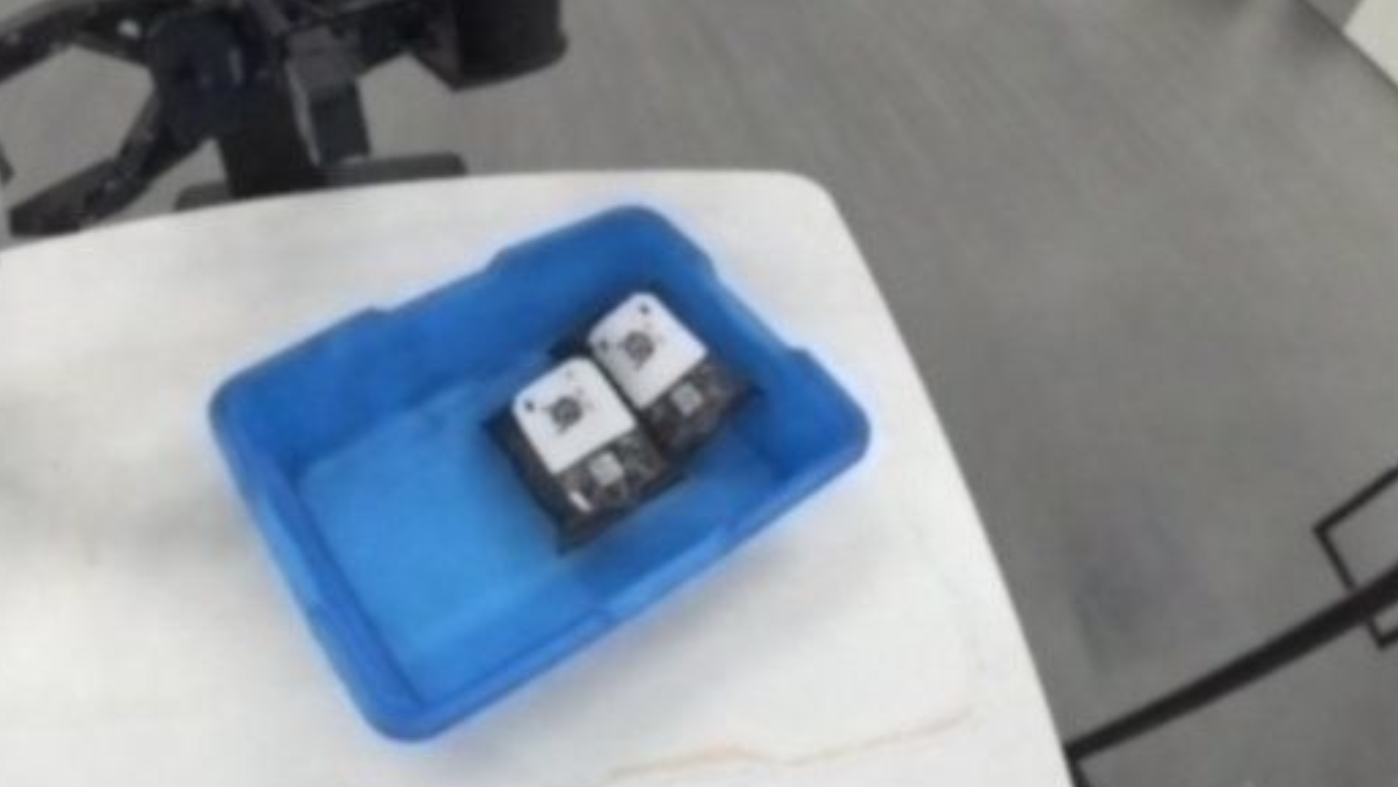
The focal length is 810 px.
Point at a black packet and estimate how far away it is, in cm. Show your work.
Position in the image: (569, 476)
Endpoints: (522, 485), (632, 415)
Span in pixels = √((632 - 522)² + (485 - 415)²) = 130 px
Actual span ≈ 7.5 cm
Depth = focal length · actual span / span in pixels = 810 · 7.5 / 130 = 46.7 cm
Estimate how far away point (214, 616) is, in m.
0.426
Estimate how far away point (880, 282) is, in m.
1.743
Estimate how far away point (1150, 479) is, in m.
1.573
